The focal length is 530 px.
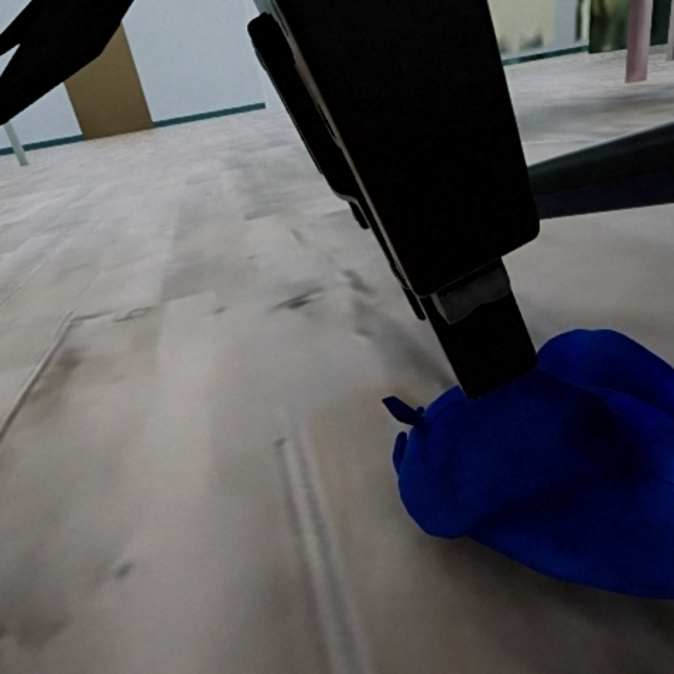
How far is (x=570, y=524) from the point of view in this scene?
198mm

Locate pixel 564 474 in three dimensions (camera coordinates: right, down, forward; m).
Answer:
(0.090, 0.054, 0.205)

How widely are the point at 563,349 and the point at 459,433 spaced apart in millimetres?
89

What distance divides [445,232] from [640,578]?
15.4 centimetres

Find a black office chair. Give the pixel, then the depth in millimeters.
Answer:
(636,163), 300 millimeters

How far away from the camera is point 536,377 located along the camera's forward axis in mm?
188

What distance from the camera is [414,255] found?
9.5cm

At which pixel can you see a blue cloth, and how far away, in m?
(615, 430), 0.202 m

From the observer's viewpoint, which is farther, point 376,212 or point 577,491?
point 577,491

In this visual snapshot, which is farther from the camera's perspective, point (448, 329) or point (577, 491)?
point (577, 491)

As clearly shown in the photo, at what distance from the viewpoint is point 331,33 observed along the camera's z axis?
73 mm

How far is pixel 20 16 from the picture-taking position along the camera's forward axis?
17.2 centimetres

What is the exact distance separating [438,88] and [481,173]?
0.016 metres

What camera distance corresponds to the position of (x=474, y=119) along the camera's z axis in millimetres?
83

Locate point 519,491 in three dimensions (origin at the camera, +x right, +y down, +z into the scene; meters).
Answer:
(0.073, 0.061, 0.208)

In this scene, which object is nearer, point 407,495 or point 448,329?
point 448,329

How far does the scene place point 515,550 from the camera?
0.200 m

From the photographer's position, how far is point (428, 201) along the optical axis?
90 mm

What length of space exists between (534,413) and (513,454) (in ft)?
0.073
